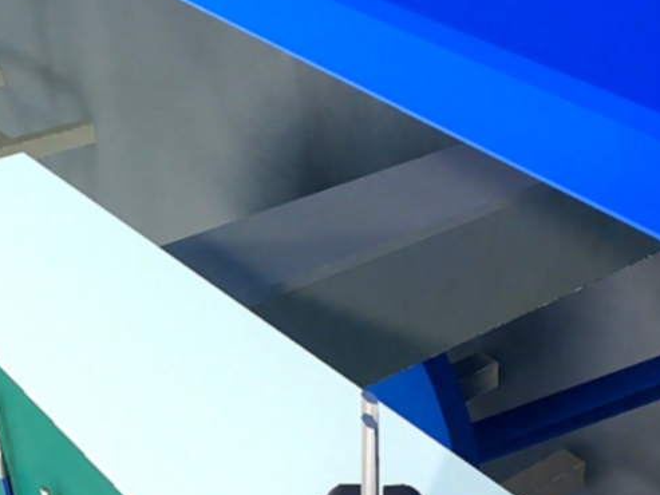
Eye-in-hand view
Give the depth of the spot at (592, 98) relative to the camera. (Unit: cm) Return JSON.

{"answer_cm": 13.3}

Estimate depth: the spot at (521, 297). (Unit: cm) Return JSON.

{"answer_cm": 30.9}

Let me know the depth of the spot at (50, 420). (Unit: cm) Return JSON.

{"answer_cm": 17.6}

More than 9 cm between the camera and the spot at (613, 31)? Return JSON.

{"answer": true}

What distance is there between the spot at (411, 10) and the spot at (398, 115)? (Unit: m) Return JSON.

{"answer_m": 1.344}

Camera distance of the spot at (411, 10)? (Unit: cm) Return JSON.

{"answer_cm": 15.7}

